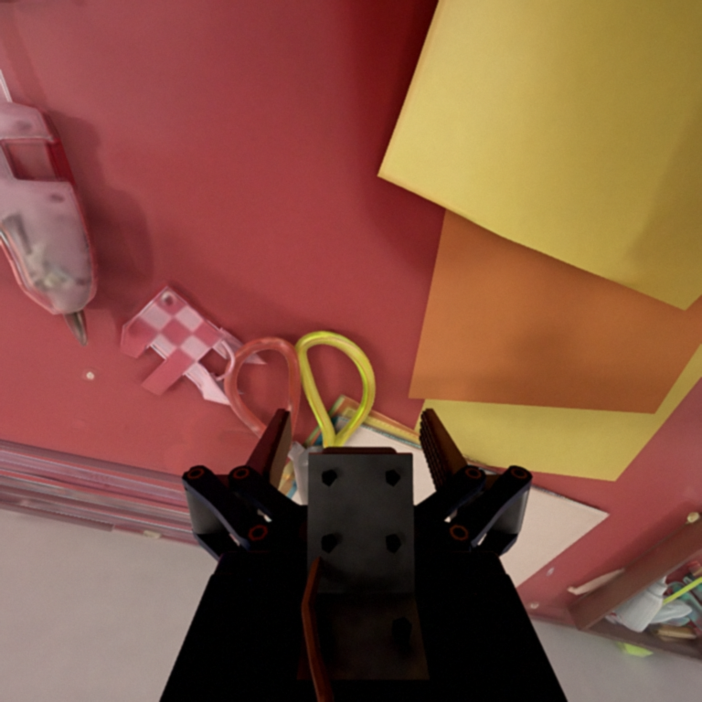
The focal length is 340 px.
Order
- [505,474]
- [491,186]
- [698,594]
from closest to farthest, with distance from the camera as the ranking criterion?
1. [505,474]
2. [491,186]
3. [698,594]

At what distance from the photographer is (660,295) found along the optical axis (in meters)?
0.21

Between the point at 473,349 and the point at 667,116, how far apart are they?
0.16 meters

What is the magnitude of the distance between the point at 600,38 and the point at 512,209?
0.08 metres

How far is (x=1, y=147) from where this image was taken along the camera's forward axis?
0.545ft

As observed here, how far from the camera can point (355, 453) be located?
0.285 feet

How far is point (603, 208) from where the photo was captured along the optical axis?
188 mm

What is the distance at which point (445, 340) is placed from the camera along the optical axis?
0.24 m

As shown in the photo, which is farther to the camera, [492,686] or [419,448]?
[419,448]

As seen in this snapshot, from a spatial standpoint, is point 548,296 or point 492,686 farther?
point 548,296

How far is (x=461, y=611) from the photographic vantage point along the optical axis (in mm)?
82

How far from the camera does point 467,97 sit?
17.0cm

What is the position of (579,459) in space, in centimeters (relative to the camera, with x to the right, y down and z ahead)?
(20.8, 9.8, 30.4)

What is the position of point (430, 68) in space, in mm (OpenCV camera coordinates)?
(39, -139, 165)

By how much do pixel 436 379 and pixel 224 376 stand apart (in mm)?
156

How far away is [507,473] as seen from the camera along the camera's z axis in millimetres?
136

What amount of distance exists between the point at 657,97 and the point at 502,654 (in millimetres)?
244
